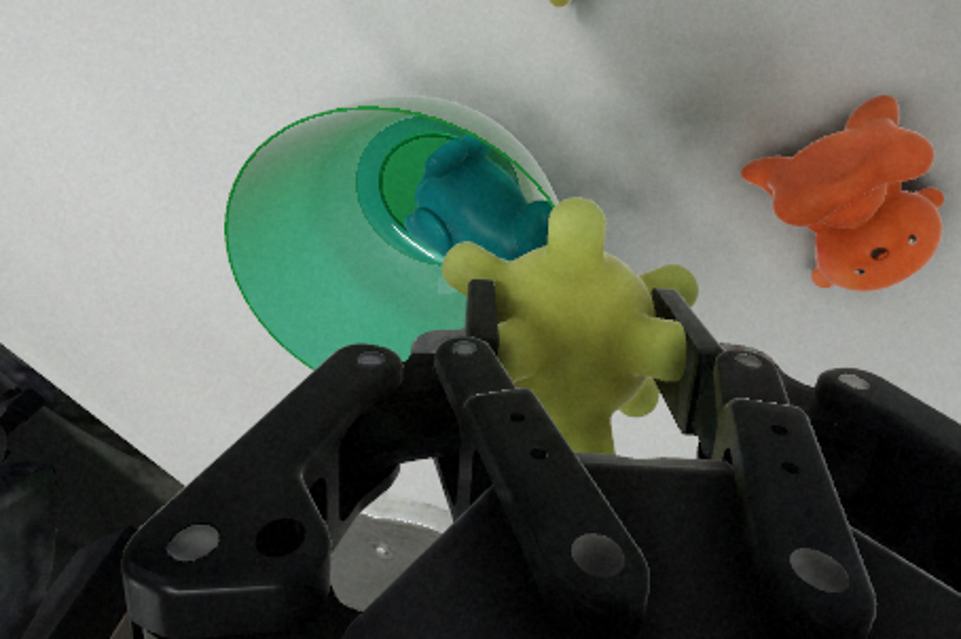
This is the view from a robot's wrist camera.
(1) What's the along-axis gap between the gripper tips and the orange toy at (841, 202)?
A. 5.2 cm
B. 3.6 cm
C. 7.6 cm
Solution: C.
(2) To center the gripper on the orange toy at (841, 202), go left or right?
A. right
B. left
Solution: A.
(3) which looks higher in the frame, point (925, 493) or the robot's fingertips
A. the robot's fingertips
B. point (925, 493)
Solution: A.
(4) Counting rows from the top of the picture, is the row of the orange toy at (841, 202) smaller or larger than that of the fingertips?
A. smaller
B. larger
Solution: A.
